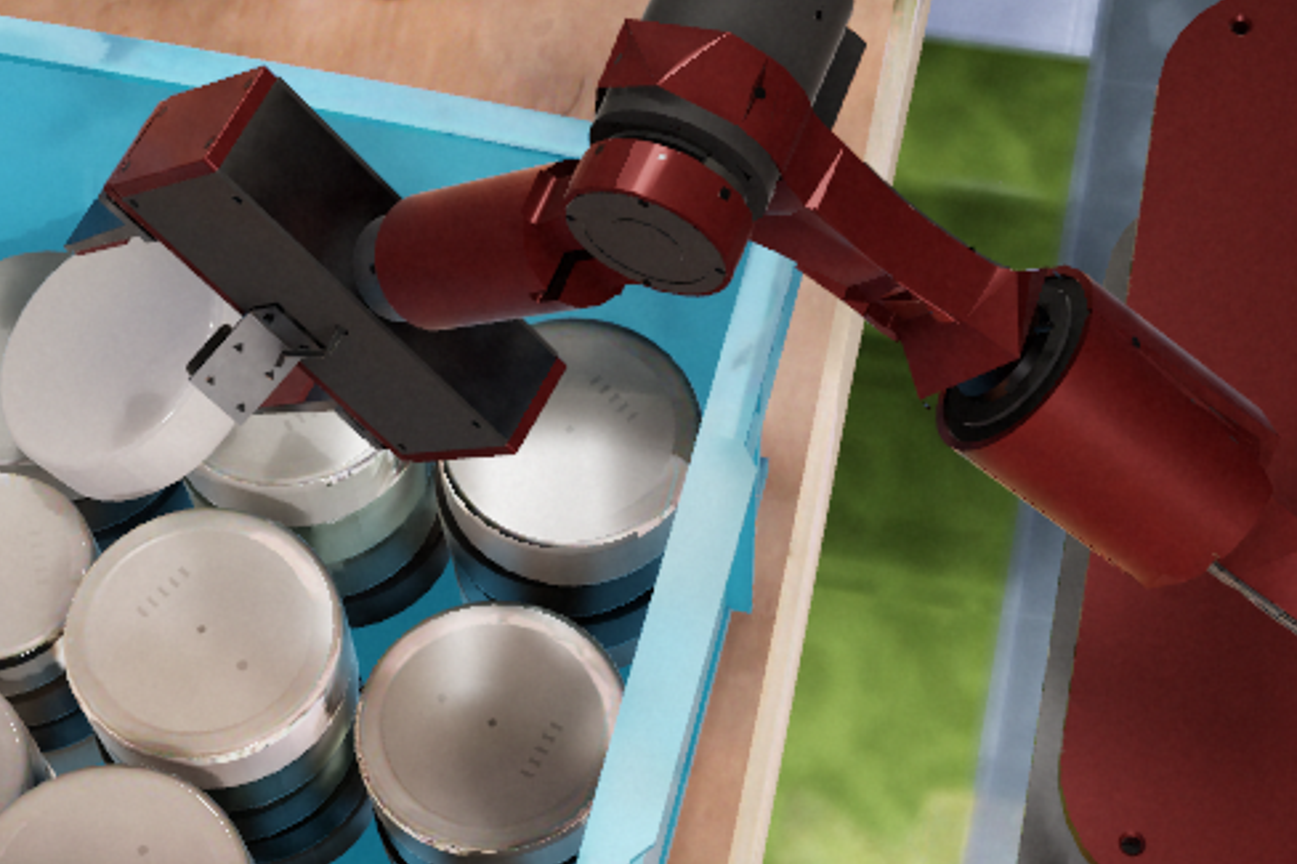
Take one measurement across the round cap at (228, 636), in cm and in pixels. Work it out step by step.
Real size ~ 11.4 cm
Opposite edges: (82, 710), (334, 584)
Size in the image = sqrt((334 - 82)**2 + (710 - 584)**2) = 282 px
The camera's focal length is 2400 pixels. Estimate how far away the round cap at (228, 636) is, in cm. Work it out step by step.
Distance from the camera = focal length * real size / size in the image = 2400 * 11.4 / 282 = 97.0 cm
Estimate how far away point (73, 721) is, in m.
1.081
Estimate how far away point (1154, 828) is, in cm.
111.7
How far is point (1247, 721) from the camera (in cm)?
113.3
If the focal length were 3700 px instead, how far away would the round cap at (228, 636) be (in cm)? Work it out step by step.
Distance from the camera = focal length * real size / size in the image = 3700 * 11.4 / 282 = 149.6 cm
